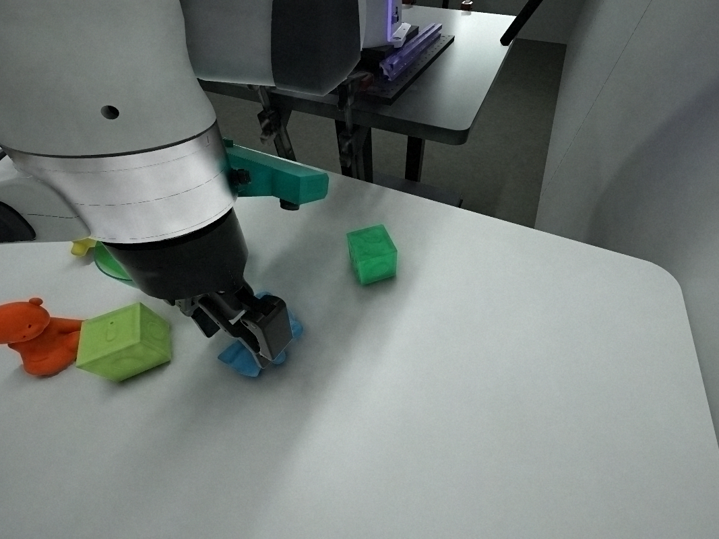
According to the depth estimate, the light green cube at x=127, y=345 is 30.4 cm from the camera.
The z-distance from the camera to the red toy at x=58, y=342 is 34.8 cm.
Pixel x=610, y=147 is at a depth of 75.9 cm.
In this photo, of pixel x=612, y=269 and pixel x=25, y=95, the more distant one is pixel x=612, y=269.
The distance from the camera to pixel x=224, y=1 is 15.2 cm.
